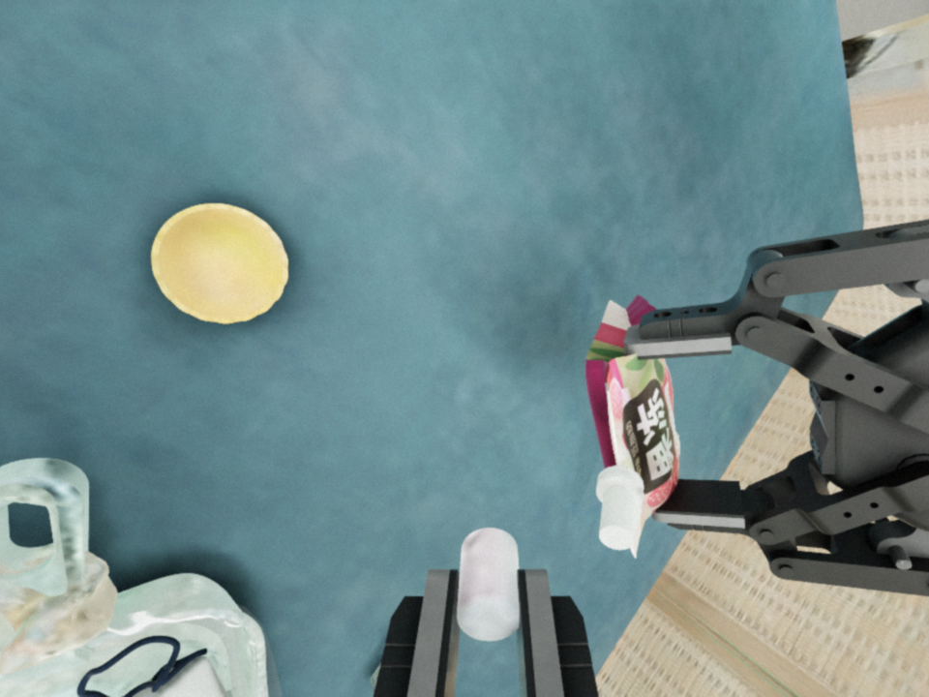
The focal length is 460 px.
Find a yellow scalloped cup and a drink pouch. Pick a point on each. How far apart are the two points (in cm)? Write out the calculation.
Yellow scalloped cup: at (235, 258), depth ≈ 19.9 cm
Drink pouch: at (626, 429), depth ≈ 17.9 cm
Gap in the image plane ≈ 17.8 cm
Depth gap = 19.9 - 17.9 = 2.0 cm
Straight-line distance = sqrt(gap in the image plane^2 + depth gap^2) = sqrt(17.8^2 + 2.0^2) = 17.9 cm
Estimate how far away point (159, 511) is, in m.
0.207
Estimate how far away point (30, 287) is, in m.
0.168
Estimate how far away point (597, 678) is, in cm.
72.7
